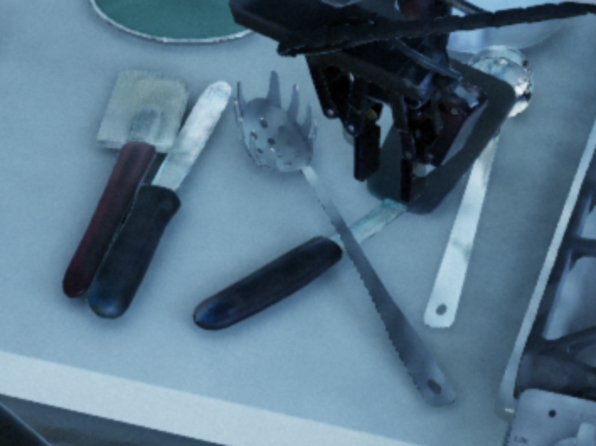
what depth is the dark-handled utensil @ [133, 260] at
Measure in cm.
143 cm.
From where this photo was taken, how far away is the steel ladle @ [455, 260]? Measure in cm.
146 cm.
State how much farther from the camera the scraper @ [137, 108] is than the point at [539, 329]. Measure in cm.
24 cm.
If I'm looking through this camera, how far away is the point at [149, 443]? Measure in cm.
142 cm.
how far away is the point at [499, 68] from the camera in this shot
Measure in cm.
158 cm.
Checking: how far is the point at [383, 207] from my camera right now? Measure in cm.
151 cm.
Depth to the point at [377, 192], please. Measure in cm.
152 cm.
